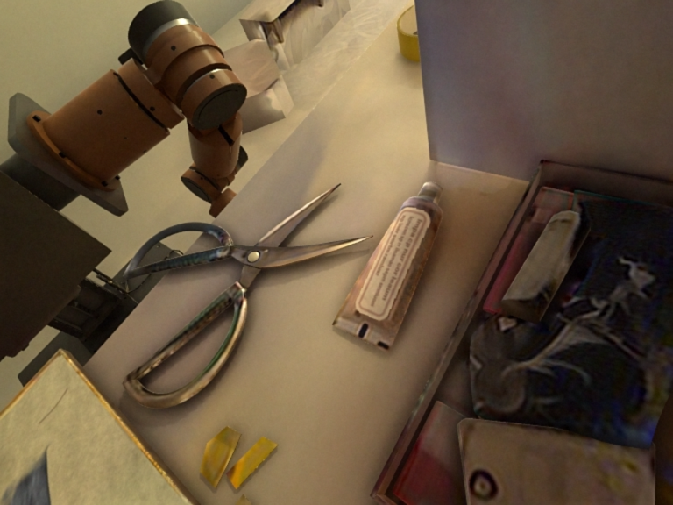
From this vantage point, how far off is the tube @ column 373, row 309? Answer in metres.
Answer: 0.209 meters.
Which is at a greater distance from the camera, point column 615, row 320 or the metal scissors @ column 269, row 259?
Answer: The metal scissors @ column 269, row 259.
Need the camera-distance difference: the yellow scrap @ column 214, row 452 minus point column 522, row 450. Answer in metres.
Answer: 0.055 meters.
Do you think the yellow strip @ column 236, row 470 or point column 10, row 458 is closer to the camera?
Answer: The yellow strip @ column 236, row 470.
what is distance of point column 34, row 445 to the camera
Answer in metres.
Answer: 0.220 meters.
